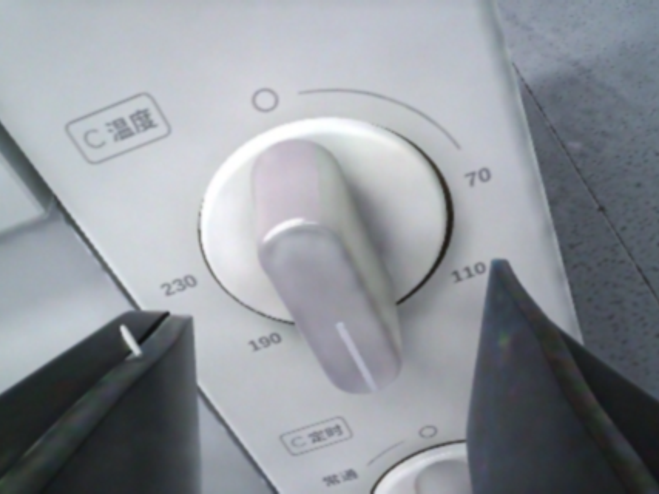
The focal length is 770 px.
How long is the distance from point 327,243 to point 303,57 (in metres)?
0.02

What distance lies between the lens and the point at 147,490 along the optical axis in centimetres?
6.4

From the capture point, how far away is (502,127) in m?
0.10

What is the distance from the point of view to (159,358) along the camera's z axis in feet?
0.21

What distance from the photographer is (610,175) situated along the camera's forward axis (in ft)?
1.09

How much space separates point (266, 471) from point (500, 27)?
93 mm

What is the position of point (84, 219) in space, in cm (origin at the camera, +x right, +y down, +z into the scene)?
(-3.4, -0.4, 10.9)

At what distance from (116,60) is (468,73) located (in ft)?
0.14

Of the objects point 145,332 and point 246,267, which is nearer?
point 145,332

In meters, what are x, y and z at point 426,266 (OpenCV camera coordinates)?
(0.015, 0.003, 0.116)

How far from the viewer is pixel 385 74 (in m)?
0.10

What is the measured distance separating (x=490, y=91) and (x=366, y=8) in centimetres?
2.0

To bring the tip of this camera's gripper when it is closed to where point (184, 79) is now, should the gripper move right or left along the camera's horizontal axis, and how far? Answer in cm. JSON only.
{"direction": "left", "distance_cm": 1.9}

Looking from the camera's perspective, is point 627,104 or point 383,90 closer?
point 383,90

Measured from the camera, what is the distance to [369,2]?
9.3cm

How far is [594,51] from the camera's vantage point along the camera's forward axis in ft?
1.33

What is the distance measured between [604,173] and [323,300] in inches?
10.57

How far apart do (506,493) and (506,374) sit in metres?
0.01

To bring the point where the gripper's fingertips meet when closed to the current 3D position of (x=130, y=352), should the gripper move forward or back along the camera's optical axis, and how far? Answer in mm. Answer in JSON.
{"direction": "back", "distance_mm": 20}

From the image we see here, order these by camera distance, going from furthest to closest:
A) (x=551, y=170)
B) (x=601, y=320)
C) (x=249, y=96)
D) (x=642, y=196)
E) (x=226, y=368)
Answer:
1. (x=551, y=170)
2. (x=642, y=196)
3. (x=601, y=320)
4. (x=226, y=368)
5. (x=249, y=96)

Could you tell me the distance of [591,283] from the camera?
290 mm

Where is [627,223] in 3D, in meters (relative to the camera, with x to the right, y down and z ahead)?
(0.118, -0.010, 0.306)

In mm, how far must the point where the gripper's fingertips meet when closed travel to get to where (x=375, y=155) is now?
31

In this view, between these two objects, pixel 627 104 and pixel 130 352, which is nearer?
pixel 130 352

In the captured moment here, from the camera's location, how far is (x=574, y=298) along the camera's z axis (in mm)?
288

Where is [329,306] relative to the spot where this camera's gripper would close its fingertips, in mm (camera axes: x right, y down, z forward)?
(-1, -6, 9)

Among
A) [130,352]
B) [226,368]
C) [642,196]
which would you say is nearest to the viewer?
[130,352]
